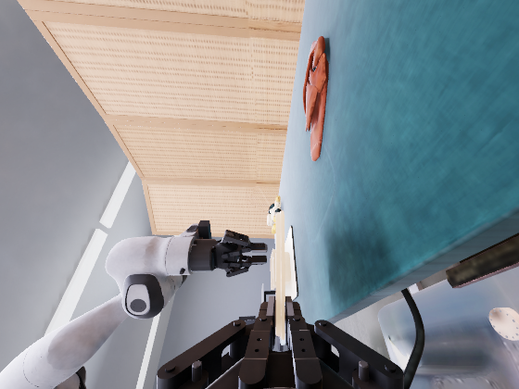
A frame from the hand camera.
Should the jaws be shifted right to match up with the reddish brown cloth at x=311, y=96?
Yes

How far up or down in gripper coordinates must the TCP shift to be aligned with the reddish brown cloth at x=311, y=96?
Move the gripper 29.5 centimeters up.

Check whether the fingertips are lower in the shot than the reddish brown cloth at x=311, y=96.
Yes.

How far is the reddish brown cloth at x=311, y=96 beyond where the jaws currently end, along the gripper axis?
Around 18.8 centimeters forward.

